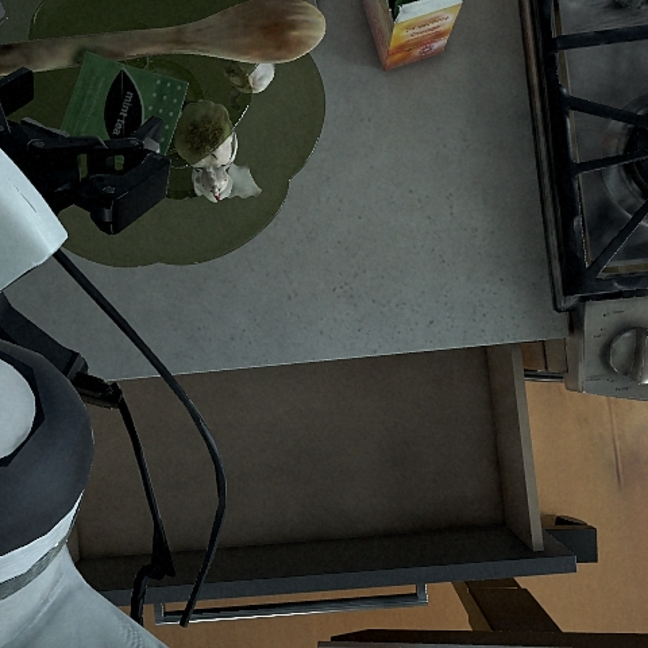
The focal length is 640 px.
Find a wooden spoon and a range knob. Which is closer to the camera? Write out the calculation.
Wooden spoon: at (251, 41), depth ≈ 46.8 cm
Range knob: at (633, 347), depth ≈ 65.2 cm
Comparison: 46.8 < 65.2
Answer: wooden spoon
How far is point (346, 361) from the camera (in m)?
0.89
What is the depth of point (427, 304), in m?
0.70
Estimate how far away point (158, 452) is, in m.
0.90
